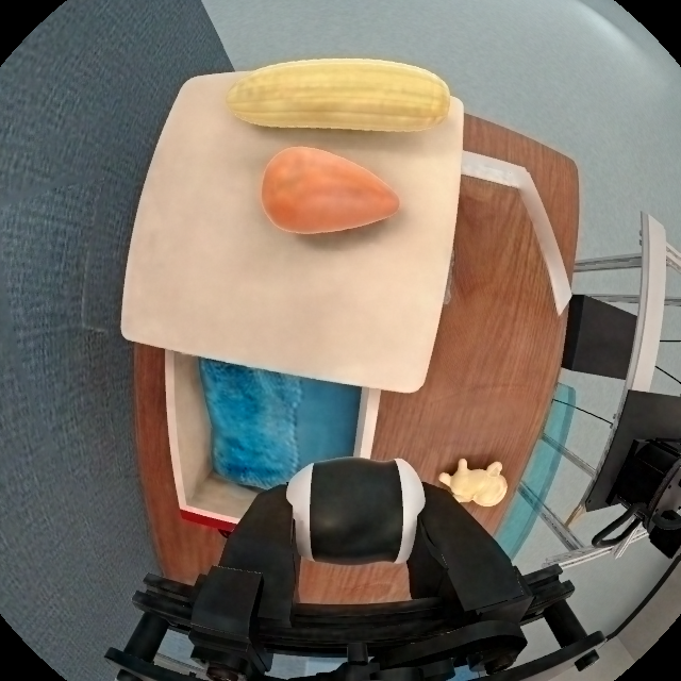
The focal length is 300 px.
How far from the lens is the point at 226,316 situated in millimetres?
123

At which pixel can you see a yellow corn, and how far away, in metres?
[294, 99], 0.086 metres

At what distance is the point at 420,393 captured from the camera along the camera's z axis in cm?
23.4

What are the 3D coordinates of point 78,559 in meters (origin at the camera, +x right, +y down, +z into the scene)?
(-0.218, 0.181, 0.132)

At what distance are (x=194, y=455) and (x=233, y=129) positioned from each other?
190 mm

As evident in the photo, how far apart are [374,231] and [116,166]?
0.206m

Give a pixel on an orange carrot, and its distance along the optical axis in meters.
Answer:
[310, 197], 0.087 meters

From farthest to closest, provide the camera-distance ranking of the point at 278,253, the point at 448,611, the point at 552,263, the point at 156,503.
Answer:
the point at 156,503 > the point at 552,263 > the point at 278,253 > the point at 448,611

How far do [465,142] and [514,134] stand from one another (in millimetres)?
59

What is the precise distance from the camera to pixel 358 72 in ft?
0.257

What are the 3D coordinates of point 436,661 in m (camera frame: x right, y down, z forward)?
(0.016, 0.054, 0.028)

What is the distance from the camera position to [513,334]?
0.746 ft

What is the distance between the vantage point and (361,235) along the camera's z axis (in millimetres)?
119

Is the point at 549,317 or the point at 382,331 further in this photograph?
the point at 549,317

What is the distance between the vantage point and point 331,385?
17.7 cm

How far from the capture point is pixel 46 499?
0.116 m

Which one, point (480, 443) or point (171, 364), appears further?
point (480, 443)

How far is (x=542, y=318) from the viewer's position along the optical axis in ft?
0.740

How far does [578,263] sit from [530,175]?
14.83 inches
